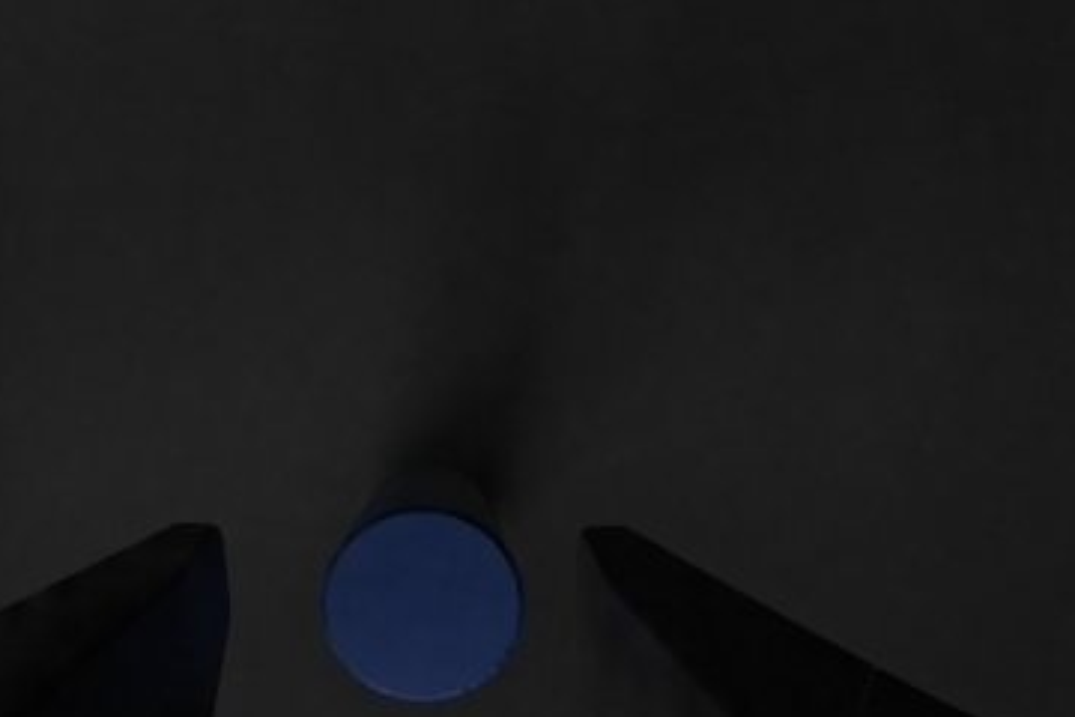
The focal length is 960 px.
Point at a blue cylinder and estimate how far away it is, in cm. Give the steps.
Pixel: (404, 598)
Edges: (325, 633), (505, 543)
Span in the image = sqrt((505 - 325)^2 + (633 - 543)^2) = 201 px
Real span ≈ 1.6 cm
Distance = focal length * real span / span in the image = 960 * 1.6 / 201 = 7.6 cm
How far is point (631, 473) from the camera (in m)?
0.121
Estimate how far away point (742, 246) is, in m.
0.125
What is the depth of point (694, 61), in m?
0.129
